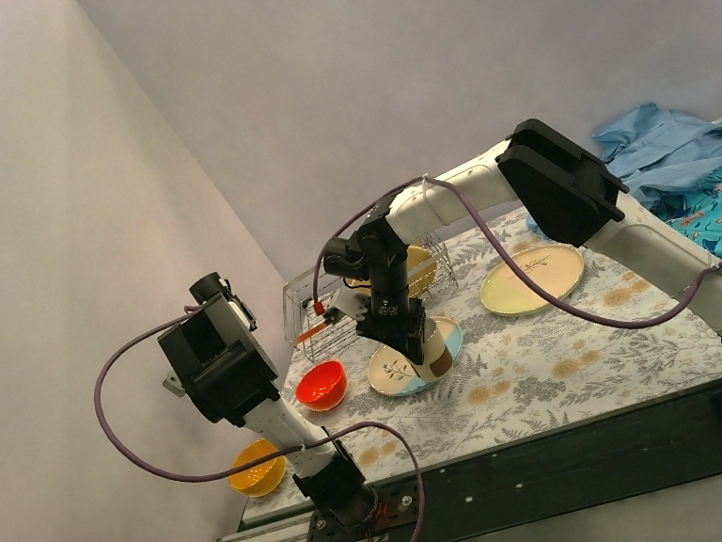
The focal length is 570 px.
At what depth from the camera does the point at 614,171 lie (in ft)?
4.033

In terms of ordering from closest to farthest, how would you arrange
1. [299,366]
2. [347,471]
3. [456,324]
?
[347,471]
[456,324]
[299,366]

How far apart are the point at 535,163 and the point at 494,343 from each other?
1.709ft

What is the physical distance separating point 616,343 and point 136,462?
70.2 cm

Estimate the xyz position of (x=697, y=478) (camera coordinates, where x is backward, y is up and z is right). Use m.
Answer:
(-0.661, -0.240, 0.390)

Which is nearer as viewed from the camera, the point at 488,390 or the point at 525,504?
the point at 525,504

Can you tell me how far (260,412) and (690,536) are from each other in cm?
49.6

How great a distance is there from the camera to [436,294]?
128.6cm

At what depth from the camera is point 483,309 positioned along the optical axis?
45.09 inches

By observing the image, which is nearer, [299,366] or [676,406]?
[676,406]

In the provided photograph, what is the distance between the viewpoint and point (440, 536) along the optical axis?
77.9cm

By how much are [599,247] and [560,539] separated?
35.9 cm

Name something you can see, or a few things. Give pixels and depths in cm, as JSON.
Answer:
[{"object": "red bowl", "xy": [321, 383], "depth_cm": 119.3}, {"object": "metal wire dish rack", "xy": [311, 332], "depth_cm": 121.2}]

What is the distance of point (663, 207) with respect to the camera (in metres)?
1.040

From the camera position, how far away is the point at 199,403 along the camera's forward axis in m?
0.631

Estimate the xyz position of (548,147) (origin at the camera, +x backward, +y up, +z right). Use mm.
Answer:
(-645, 140, 212)

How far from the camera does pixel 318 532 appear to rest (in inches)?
35.20

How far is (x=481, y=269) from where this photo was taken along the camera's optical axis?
49.93 inches
